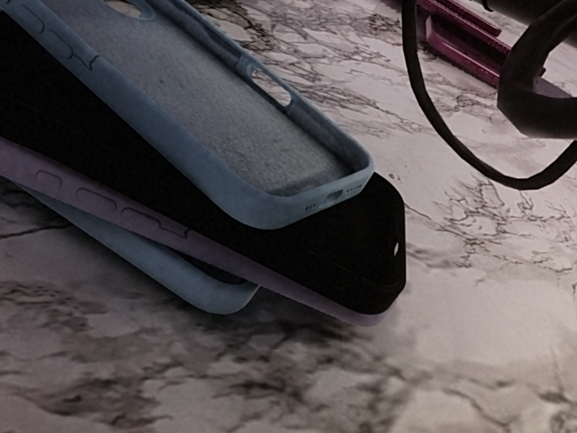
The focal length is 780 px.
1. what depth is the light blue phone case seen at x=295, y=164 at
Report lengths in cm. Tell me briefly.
It's roughly 25.7 cm from the lens.
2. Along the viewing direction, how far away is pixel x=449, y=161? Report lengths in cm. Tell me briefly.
It's 43.4 cm away.
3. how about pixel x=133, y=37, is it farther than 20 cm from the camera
Yes.
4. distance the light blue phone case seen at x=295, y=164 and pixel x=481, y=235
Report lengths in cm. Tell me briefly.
About 15.4 cm, straight-line.
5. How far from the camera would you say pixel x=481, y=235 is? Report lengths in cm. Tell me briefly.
It's about 37.9 cm away.
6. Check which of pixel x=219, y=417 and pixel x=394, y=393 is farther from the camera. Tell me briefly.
Pixel x=394, y=393 is the more distant one.
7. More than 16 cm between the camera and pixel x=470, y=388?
Yes.
